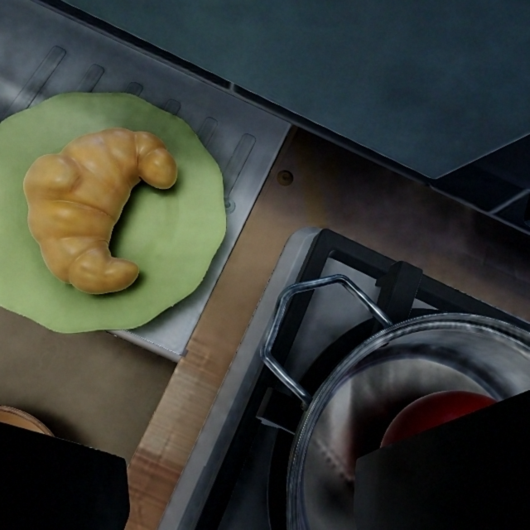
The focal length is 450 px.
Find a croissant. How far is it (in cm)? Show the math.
Location: (79, 197)
Endpoints: (60, 279), (120, 127)
Span in pixels = √((120 − 60)² + (279 − 127)²) = 163 px
Physical span ≈ 5.9 cm
Depth = focal length × physical span / span in pixels = 450 × 5.9 / 163 = 16.3 cm
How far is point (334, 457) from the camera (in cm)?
14.1
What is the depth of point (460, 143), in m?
0.13
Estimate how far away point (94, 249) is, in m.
0.16
